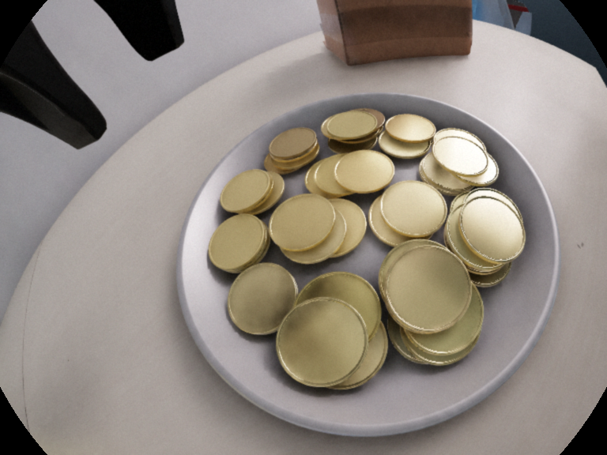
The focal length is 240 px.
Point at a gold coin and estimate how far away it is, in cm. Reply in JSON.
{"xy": [242, 195], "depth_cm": 13.5}
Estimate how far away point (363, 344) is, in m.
0.072
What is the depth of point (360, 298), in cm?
8.4
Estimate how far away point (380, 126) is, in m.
0.139
